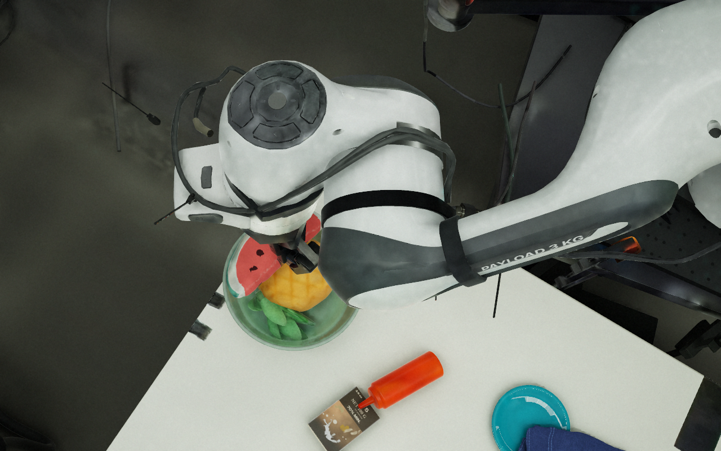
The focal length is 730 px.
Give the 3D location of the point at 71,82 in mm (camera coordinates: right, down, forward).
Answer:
(-731, -363, 1843)

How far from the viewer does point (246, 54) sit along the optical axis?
6.317 feet

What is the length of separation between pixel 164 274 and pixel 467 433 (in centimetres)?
100.6

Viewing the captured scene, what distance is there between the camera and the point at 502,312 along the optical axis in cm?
96.7

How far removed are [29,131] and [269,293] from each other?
3.933ft

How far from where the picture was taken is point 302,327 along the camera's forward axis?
2.993 ft

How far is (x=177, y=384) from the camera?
890 millimetres

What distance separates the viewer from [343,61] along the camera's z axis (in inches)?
76.87

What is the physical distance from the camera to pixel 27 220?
5.625ft

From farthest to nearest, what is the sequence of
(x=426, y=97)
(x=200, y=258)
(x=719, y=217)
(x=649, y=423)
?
(x=200, y=258) → (x=719, y=217) → (x=649, y=423) → (x=426, y=97)

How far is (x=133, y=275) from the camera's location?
1701 millimetres

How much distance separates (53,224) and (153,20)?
0.607 metres

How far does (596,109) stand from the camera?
478 millimetres

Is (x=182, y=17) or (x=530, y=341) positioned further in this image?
(x=182, y=17)

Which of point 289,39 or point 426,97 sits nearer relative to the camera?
point 426,97

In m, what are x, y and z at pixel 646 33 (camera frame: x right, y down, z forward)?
(0.183, -0.123, 0.466)

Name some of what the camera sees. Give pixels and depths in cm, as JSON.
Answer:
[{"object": "red toy squeeze bottle", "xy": [409, 377], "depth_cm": 88.7}]

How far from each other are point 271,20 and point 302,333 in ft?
4.244
